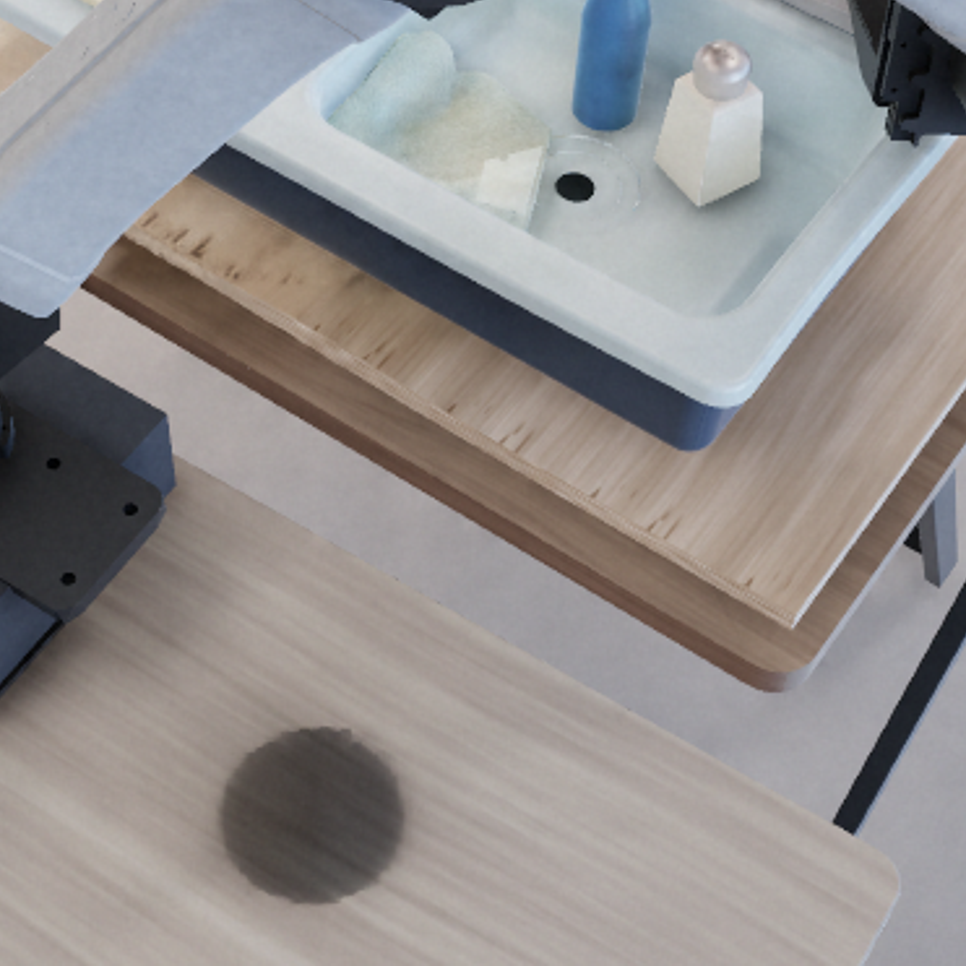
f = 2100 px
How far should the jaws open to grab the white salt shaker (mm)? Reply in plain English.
The physical width of the white salt shaker comes out to 44 mm.

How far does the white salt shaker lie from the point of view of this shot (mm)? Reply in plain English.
From the viewpoint of this photo, the white salt shaker is 926 mm away.

